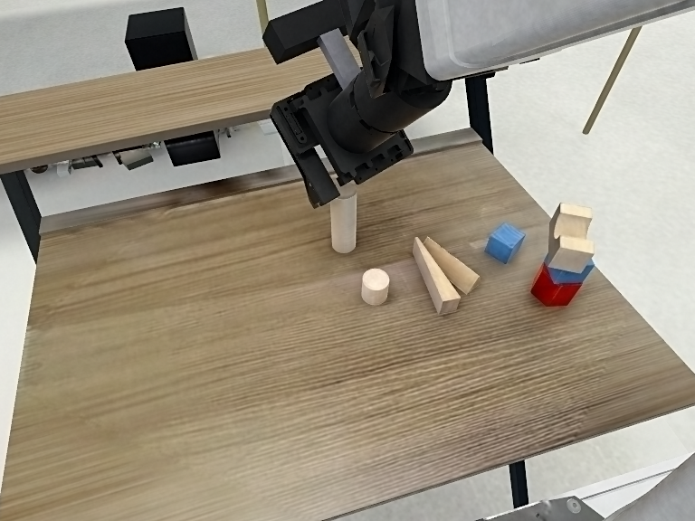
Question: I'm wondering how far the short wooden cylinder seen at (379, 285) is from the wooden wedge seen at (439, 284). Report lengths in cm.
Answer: 6.3 cm

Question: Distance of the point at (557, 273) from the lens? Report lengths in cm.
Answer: 44.7 cm

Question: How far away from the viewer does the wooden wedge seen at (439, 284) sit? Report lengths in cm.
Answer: 47.0 cm

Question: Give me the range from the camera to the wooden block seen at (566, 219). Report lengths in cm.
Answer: 44.0 cm

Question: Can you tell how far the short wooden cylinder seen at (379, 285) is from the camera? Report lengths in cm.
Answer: 46.7 cm

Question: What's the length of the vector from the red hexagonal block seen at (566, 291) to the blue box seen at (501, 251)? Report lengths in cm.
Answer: 8.1 cm

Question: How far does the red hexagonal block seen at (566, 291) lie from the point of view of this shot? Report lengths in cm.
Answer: 46.4 cm

